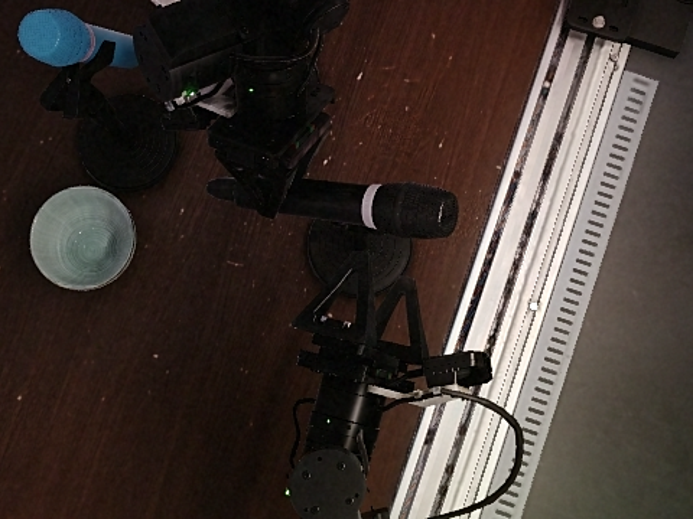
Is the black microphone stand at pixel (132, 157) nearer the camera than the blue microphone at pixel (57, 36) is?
No
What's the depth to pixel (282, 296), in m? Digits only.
1.049
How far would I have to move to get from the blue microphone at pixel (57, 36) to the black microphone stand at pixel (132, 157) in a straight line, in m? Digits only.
0.304
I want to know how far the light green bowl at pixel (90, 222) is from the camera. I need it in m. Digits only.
1.050
